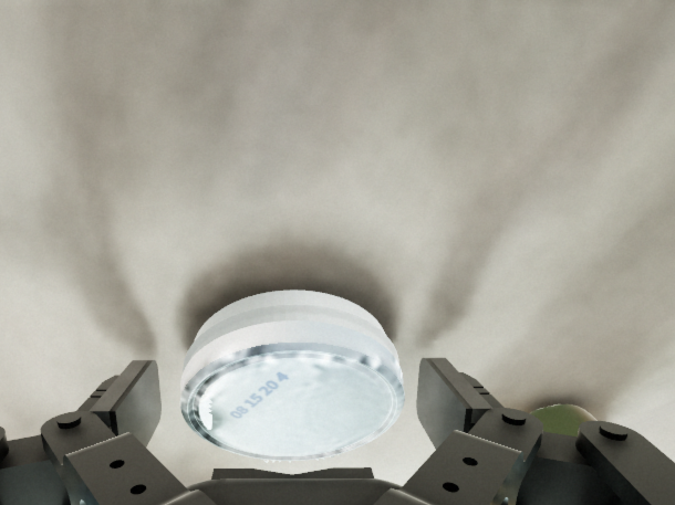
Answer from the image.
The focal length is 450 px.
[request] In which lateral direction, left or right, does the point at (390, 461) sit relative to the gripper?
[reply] Right for the point at (390, 461).
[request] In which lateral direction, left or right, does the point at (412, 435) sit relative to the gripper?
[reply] Right for the point at (412, 435).
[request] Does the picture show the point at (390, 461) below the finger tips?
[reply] Yes.
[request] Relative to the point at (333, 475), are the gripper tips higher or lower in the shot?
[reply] In the shot, the gripper tips appear higher than the point at (333, 475).
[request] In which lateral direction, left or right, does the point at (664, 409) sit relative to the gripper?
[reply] Right for the point at (664, 409).
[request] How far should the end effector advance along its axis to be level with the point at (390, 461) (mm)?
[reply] 44 millimeters forward.
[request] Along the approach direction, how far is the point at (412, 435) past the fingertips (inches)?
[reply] 1.3 inches from the fingertips.
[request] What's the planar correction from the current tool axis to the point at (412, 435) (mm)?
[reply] It's 55 millimeters right and 42 millimeters down in the gripper's frame.
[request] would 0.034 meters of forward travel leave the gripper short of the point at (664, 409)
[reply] no
